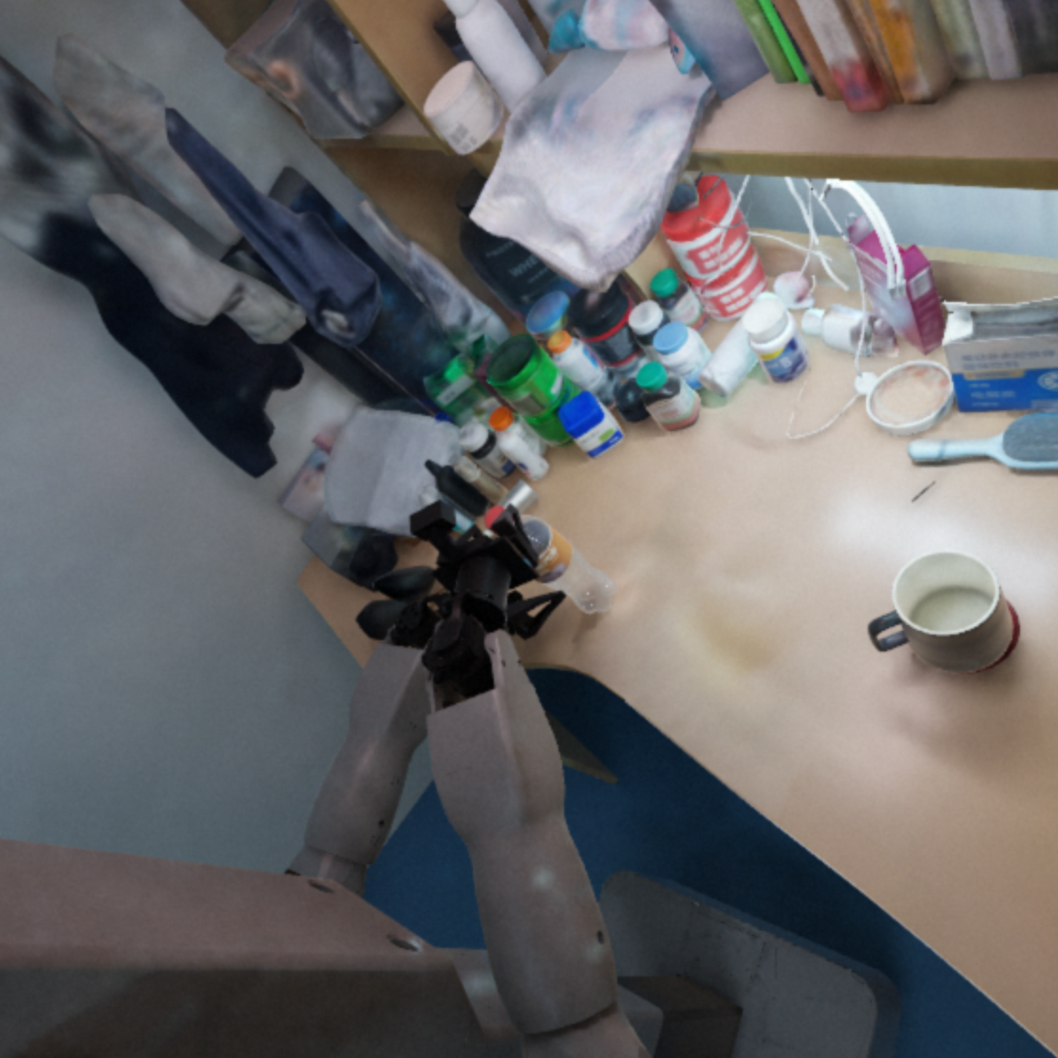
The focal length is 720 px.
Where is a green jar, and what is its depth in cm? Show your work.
Position in the image: (517, 358)
Opposite edges: (499, 346), (552, 408)
Size in pixels = sqrt((552 - 499)^2 + (408 - 346)^2) = 82 px
True size ≈ 12.6 cm
Distance from the camera = focal length * true size / size in pixels = 720 * 12.6 / 82 = 110.6 cm
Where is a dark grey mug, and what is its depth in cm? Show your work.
Position in the image: (963, 635)
Opposite edges: (892, 592), (1012, 629)
Size in pixels = sqrt((1012 - 892)^2 + (629 - 592)^2) = 126 px
True size ≈ 11.5 cm
Distance from the camera = focal length * true size / size in pixels = 720 * 11.5 / 126 = 65.7 cm
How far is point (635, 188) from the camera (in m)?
0.585
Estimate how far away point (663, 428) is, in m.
1.077
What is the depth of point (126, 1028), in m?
0.400
